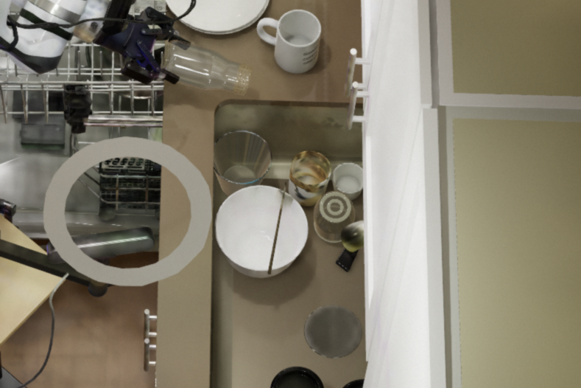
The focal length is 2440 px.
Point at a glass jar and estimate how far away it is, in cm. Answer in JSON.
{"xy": [205, 60], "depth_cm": 444.3}
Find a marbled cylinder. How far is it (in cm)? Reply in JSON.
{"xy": [318, 172], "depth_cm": 470.3}
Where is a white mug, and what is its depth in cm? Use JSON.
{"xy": [302, 46], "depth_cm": 450.0}
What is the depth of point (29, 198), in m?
5.22
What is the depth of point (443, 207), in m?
2.92
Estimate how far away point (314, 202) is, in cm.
468.7
